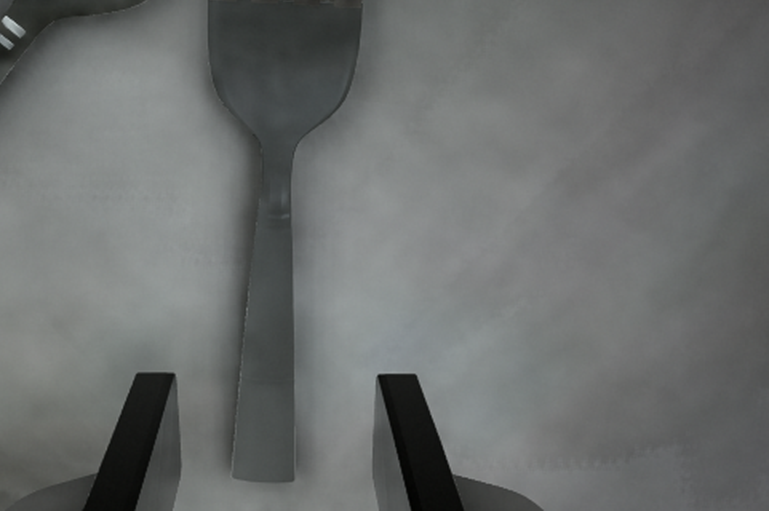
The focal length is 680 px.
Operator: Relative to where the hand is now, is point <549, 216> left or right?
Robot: right
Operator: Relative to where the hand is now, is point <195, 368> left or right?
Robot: left
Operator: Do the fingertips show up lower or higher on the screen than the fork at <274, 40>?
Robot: lower
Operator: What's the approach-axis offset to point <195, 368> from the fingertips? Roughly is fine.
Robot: 6 centimetres
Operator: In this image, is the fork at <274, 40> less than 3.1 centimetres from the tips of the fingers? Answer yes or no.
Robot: no
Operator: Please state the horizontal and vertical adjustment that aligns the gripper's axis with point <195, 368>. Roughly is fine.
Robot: left 2 centimetres and down 2 centimetres
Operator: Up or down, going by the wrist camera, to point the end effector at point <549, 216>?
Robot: up
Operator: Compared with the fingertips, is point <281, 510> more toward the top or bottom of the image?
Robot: bottom
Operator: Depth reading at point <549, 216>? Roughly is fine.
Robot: 16 centimetres
